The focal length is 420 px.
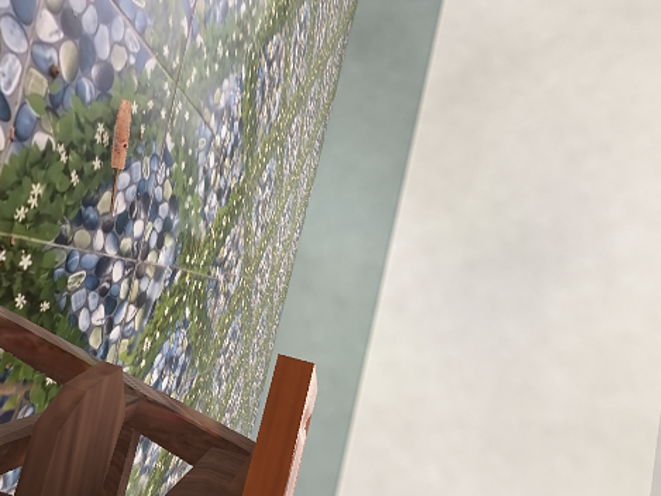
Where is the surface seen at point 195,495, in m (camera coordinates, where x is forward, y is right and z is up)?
(0.243, -0.091, -0.159)

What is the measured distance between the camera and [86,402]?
24.1 cm

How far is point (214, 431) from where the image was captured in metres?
0.343

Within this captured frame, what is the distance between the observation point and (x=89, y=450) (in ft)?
0.832

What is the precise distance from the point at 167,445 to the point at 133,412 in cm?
4.6

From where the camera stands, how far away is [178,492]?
245mm

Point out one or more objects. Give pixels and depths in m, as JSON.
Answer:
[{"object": "chisel", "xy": [124, 126], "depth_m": 0.667}]

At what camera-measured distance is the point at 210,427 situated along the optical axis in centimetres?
34.9

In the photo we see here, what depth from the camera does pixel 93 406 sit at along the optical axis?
0.250 m

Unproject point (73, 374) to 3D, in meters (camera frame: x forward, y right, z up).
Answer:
(0.383, -0.279, -0.134)

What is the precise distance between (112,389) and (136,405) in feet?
0.328

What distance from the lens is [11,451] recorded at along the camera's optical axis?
0.670 ft

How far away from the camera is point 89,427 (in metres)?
0.249
